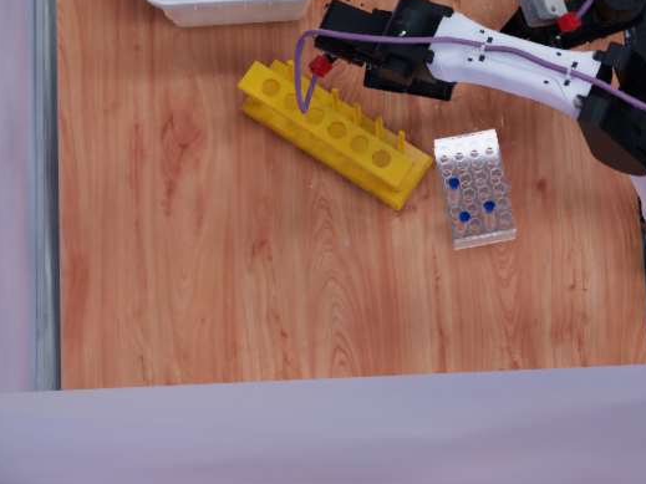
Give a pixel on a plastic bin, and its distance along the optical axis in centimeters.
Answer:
(243, 11), 251.6 centimeters

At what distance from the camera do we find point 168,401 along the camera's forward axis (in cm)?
161.9

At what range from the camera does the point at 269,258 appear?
2.512m

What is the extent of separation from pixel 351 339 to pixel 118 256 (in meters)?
0.303

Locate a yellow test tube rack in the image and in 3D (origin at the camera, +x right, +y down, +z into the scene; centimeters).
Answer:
[339,137], at (2.0, -12.8, 253.3)

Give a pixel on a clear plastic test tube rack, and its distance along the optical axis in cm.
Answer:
[488,141], 253.3 cm

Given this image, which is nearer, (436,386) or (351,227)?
(436,386)

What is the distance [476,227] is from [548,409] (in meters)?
0.812

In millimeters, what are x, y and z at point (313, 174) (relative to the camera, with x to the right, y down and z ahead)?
(-12, -83, 2537)

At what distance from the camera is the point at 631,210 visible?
2.512 metres

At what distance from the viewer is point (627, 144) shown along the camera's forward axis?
209.4cm

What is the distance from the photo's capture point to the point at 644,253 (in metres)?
2.510

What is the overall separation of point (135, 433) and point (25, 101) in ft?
2.862

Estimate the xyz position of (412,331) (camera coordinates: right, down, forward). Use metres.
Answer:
(0.108, 0.108, 2.482)

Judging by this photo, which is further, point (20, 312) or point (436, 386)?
point (20, 312)

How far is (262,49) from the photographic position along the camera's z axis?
2581 millimetres

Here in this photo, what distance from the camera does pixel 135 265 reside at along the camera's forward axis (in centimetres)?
251.5

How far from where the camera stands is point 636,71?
2.089 meters

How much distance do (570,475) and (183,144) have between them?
726 millimetres

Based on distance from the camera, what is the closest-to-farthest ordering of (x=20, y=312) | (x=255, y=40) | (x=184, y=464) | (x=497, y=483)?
(x=184, y=464) → (x=497, y=483) → (x=20, y=312) → (x=255, y=40)
